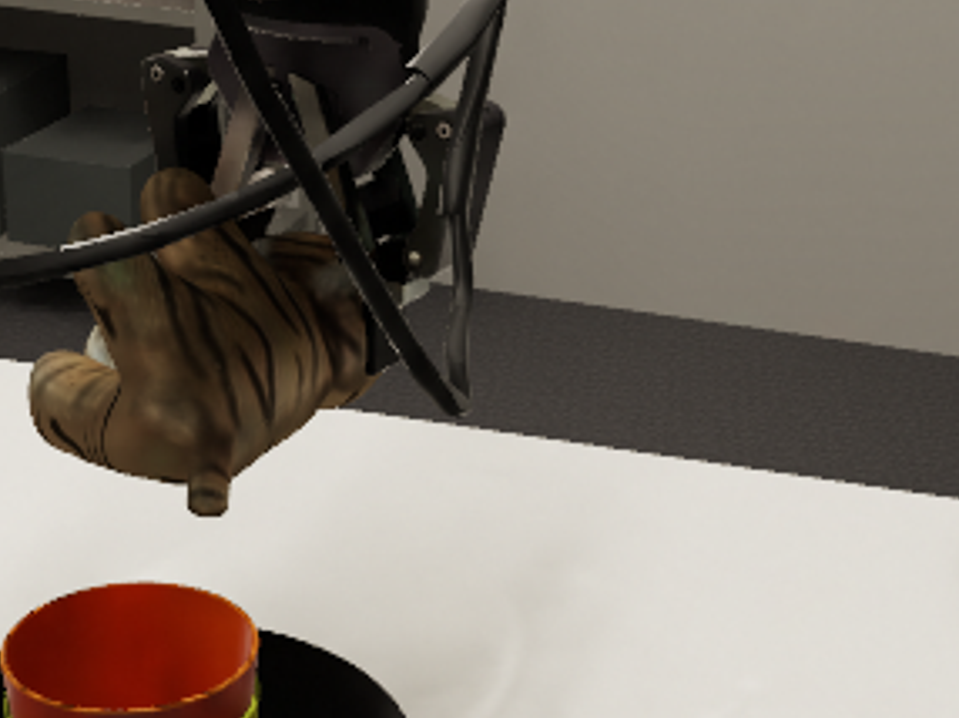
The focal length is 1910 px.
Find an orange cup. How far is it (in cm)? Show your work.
Pixel: (62, 686)
Edges: (3, 671), (254, 671)
Span in the image = 254 - 3 = 251 px
Real span ≈ 7.8 cm
Distance from the camera = focal length × real span / span in the image = 1910 × 7.8 / 251 = 59.4 cm
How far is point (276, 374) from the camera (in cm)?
63.1
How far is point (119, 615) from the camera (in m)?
0.61
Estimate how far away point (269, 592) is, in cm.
83.2
